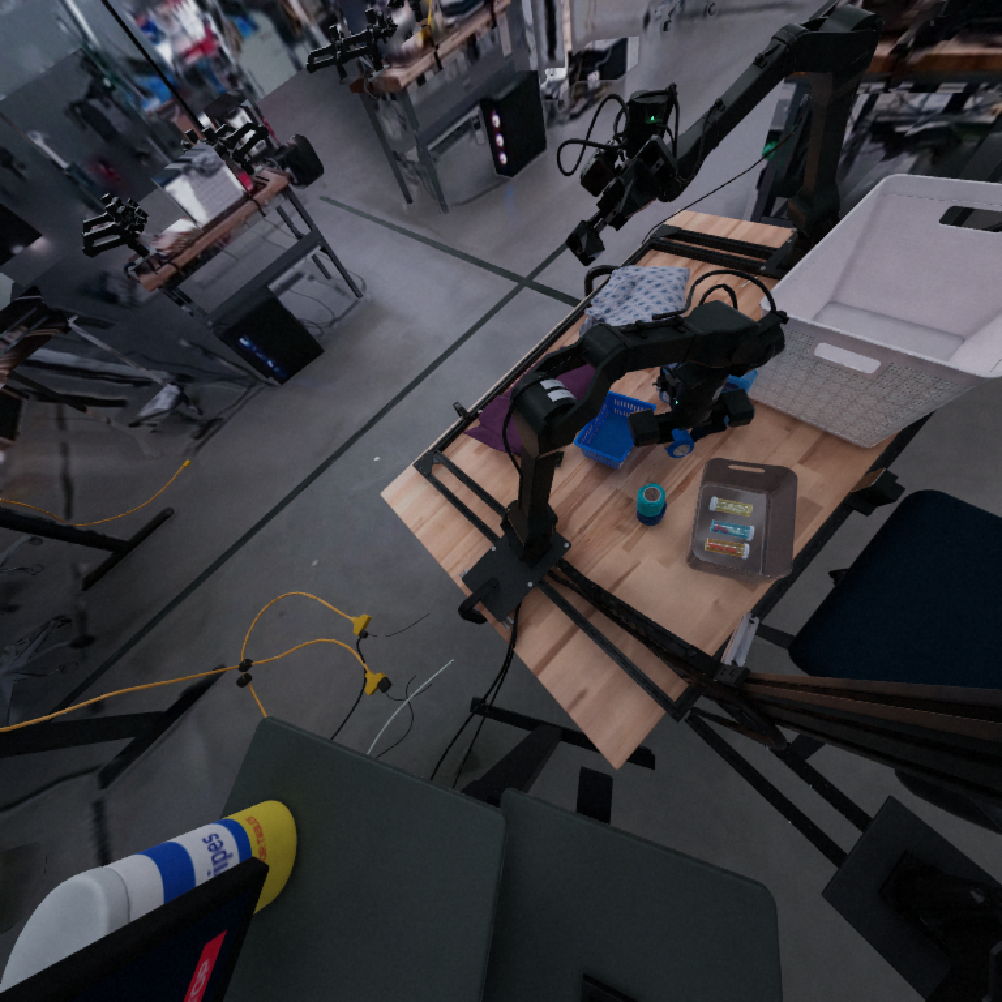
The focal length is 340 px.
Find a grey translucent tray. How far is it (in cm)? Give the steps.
Position in the image: (774, 525)
Endpoints: (736, 580), (752, 463)
Size in pixels = √((752 − 736)² + (580 − 463)²) = 118 px
Actual size ≈ 20.5 cm
Depth = focal length × actual size / size in pixels = 340 × 20.5 / 118 = 59.1 cm
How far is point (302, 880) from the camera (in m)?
0.469
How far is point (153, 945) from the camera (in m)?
0.230
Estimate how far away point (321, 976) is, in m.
0.420
